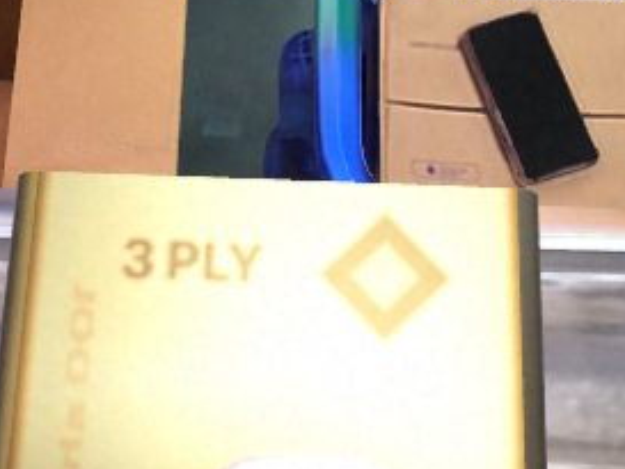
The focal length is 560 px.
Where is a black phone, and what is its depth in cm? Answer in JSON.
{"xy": [523, 46], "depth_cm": 53.7}
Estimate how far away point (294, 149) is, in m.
0.822
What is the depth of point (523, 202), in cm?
7.1
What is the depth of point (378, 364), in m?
0.068
